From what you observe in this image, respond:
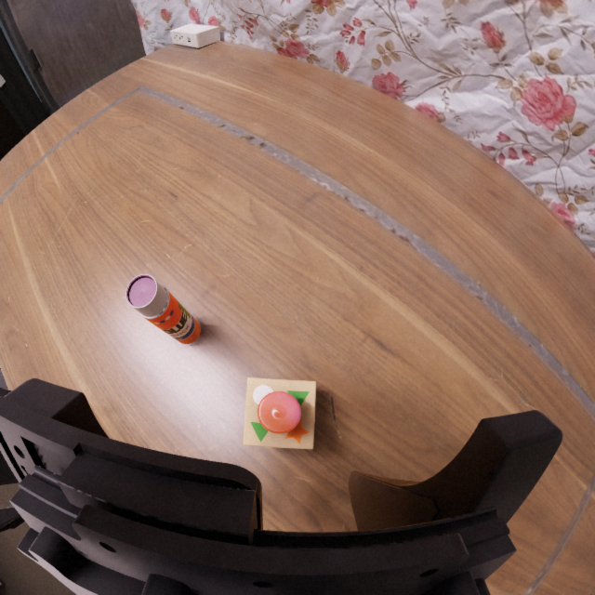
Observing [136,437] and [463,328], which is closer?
[136,437]

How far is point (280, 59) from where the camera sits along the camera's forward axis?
1.552 feet

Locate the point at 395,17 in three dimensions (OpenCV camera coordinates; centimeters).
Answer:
(14.7, -42.1, 27.7)

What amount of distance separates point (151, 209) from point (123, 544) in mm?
360

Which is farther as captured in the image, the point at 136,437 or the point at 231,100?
the point at 231,100

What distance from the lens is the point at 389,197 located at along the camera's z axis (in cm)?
32.6

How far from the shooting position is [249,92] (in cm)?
41.4

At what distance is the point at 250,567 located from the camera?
21mm

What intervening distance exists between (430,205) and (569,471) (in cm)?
38.8

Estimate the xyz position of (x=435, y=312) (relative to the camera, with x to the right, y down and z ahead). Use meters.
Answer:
(0.139, 0.015, 0.273)

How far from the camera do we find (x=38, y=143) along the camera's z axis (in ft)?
1.30

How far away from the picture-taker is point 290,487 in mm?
212

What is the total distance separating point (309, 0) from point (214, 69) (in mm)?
243

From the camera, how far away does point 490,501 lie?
0.04m

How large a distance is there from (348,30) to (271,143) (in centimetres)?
27.5

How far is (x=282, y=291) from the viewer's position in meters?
0.28

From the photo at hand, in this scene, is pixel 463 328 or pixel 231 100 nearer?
pixel 463 328
